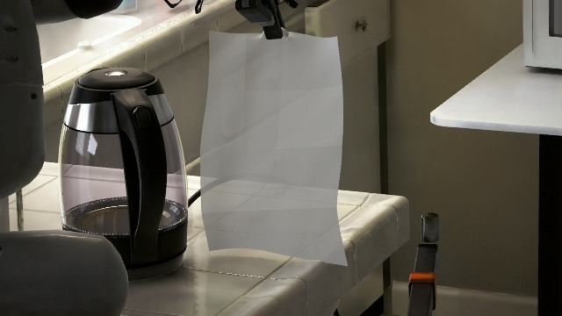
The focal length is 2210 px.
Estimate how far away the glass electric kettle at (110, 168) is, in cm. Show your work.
Real span ≈ 15.6 cm
Opposite edges: (57, 168), (185, 168)
Span in the image = 185 − 57 = 128 px
Depth = focal length × real span ÷ span in the image = 2210 × 15.6 ÷ 128 = 269.3 cm
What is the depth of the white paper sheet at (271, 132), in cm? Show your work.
Real span ≈ 26.9 cm
Opposite edges: (269, 39), (274, 252)
Span in the image = √((274 − 269)² + (252 − 39)²) = 213 px
Depth = focal length × real span ÷ span in the image = 2210 × 26.9 ÷ 213 = 279.1 cm
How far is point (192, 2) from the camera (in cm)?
426.3
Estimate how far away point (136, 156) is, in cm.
260.3
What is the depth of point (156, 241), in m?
2.68
